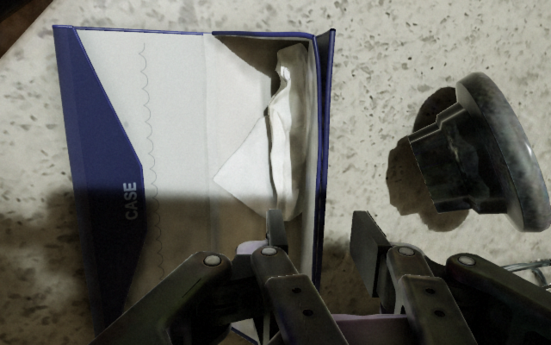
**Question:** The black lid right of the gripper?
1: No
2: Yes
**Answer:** 2

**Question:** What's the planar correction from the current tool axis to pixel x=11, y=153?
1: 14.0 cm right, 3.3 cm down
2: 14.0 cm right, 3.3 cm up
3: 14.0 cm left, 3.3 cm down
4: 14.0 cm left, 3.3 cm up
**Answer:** 4

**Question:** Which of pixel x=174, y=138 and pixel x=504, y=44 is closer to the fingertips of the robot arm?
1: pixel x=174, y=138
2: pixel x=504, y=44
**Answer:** 1

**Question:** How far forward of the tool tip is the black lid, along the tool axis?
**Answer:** 1.3 cm.

